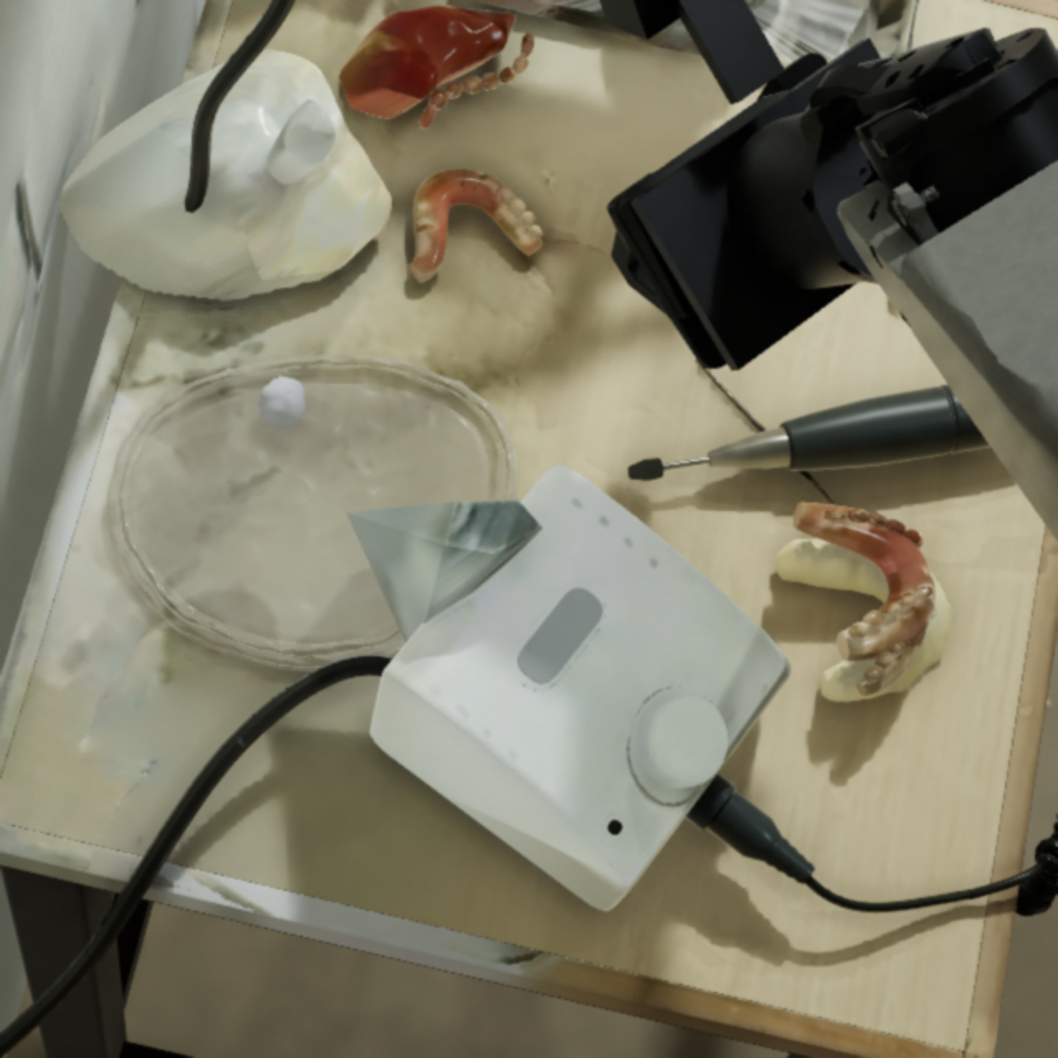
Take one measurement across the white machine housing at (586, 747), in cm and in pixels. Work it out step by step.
Real span ≈ 15.8 cm
Edges: (553, 465), (605, 910)
Span in pixels = √((605 − 553)² + (910 − 465)²) = 448 px
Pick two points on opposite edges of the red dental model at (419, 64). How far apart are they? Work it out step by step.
Real span ≈ 7.4 cm
Edges: (349, 104), (511, 13)
Span in pixels = √((511 − 349)² + (104 − 13)²) = 186 px
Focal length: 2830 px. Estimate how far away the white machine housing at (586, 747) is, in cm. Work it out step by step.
Depth = focal length × real span / span in pixels = 2830 × 15.8 / 448 = 99.8 cm
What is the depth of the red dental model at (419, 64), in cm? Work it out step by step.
Depth = focal length × real span / span in pixels = 2830 × 7.4 / 186 = 112.6 cm
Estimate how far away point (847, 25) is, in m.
1.16
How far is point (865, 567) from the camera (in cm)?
106.7
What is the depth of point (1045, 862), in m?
1.04
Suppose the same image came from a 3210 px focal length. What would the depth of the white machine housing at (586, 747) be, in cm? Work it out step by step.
Depth = focal length × real span / span in pixels = 3210 × 15.8 / 448 = 113.2 cm
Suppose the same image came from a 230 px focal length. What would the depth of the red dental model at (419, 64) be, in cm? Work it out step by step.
Depth = focal length × real span / span in pixels = 230 × 7.4 / 186 = 9.2 cm
